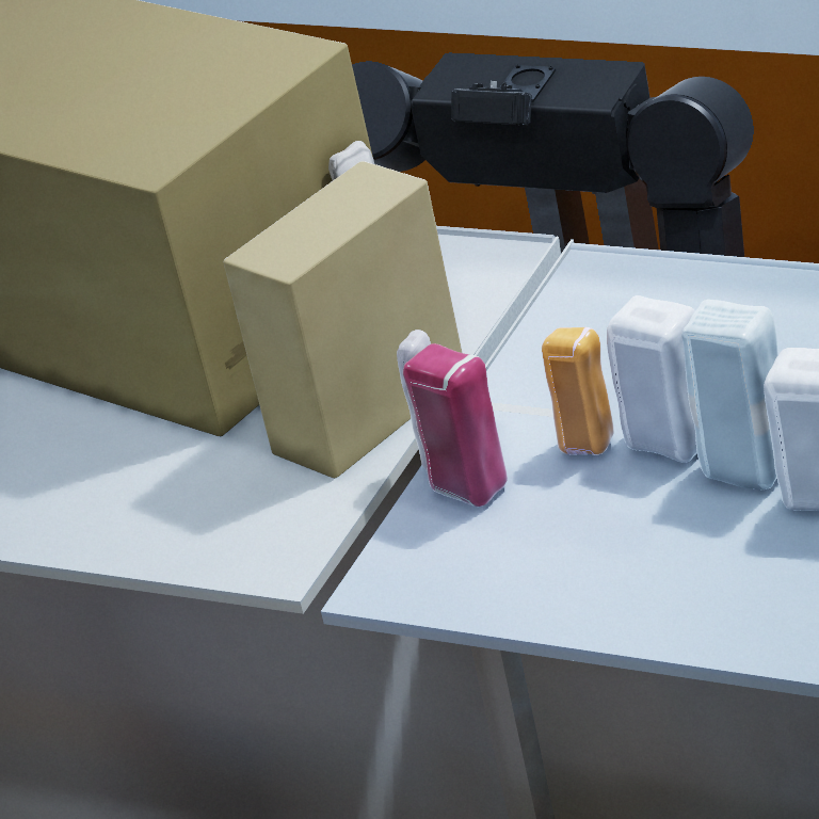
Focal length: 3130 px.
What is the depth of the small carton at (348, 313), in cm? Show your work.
Physical size ≈ 25.4 cm
Opposite edges: (317, 192), (381, 442)
Apparent size = sqrt((381 - 317)^2 + (442 - 192)^2) = 258 px
Distance = focal length * physical size / apparent size = 3130 * 25.4 / 258 = 308.1 cm
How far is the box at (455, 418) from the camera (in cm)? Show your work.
Physical size ≈ 15.9 cm
Opposite edges: (438, 344), (476, 506)
Apparent size = sqrt((476 - 438)^2 + (506 - 344)^2) = 166 px
Distance = focal length * physical size / apparent size = 3130 * 15.9 / 166 = 299.8 cm
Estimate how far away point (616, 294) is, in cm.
321.2
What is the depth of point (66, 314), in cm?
317.4
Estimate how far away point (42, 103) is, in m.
3.157
